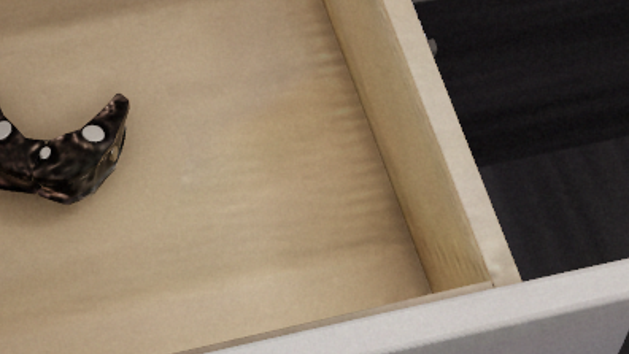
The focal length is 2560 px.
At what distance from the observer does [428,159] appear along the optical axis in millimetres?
1100

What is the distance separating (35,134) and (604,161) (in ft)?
3.190

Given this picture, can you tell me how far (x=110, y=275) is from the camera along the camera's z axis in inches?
44.24

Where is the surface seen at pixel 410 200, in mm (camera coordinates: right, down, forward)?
(43, 11, 1139)

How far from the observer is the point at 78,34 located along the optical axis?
1.189 meters

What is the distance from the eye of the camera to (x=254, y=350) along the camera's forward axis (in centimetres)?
99.6

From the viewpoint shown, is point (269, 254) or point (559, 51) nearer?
point (269, 254)

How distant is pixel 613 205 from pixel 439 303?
1.042 metres

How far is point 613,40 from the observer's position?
2125mm

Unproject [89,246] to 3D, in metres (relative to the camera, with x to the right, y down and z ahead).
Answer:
(-0.099, 0.031, 1.130)

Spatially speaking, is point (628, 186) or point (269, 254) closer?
point (269, 254)

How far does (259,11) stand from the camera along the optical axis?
3.959 ft

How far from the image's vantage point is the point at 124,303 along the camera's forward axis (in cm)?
111.7

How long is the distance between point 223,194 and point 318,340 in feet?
0.545

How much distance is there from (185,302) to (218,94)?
0.111 meters

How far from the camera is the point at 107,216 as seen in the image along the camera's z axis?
1139 millimetres

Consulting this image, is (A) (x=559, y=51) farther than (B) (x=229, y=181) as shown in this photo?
Yes
